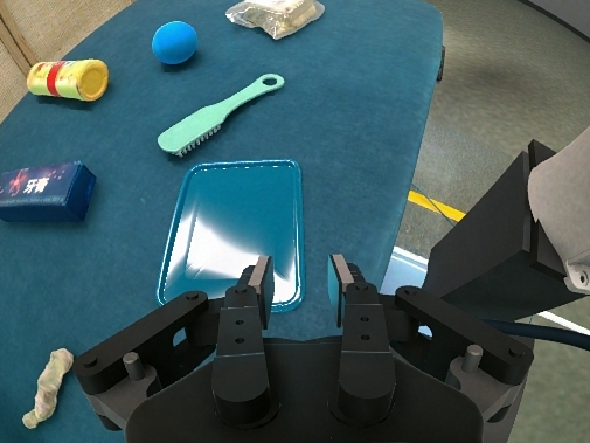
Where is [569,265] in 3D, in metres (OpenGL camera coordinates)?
(0.270, -0.044, -0.203)

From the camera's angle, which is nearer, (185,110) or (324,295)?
(324,295)

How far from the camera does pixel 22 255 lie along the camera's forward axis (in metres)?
0.24

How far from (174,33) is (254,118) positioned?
174mm

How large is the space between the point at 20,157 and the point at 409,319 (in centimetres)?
51.8

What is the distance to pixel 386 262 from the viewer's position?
231mm

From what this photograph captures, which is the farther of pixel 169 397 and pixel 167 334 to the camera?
pixel 167 334

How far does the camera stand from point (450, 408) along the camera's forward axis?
5.1cm

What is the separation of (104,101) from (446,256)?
0.59 metres

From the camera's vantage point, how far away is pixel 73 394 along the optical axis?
7.09 inches

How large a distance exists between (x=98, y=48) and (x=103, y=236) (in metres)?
0.44

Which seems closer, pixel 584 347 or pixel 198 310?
pixel 198 310

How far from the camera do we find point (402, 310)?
0.334 feet

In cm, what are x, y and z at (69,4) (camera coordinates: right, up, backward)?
(-68.7, 66.1, -54.8)

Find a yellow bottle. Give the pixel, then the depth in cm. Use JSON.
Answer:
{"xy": [50, 80], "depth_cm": 30.8}

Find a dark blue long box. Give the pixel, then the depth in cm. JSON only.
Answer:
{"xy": [33, 194], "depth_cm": 22.7}

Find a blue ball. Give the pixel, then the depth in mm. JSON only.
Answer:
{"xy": [177, 43], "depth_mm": 318}

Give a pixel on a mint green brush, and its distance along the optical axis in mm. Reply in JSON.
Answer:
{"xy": [192, 129], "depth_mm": 279}

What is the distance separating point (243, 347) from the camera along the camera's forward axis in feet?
0.23

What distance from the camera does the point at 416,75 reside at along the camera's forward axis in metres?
0.34

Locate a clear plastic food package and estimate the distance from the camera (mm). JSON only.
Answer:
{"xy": [278, 9], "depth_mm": 357}

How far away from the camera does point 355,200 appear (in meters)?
0.26
